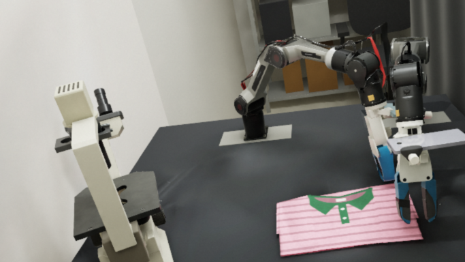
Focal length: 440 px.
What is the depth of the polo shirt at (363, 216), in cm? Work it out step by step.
Real size ≈ 32.4 cm
Edges: (276, 227), (415, 210)
Size in the image = sqrt((415 - 276)^2 + (227 - 210)^2) = 140 px
Distance from the camera = focal length * real size / size in the image = 440 * 32.4 / 140 = 101.8 cm
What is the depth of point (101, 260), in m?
0.874
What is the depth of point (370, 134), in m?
1.115
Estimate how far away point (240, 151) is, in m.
1.446
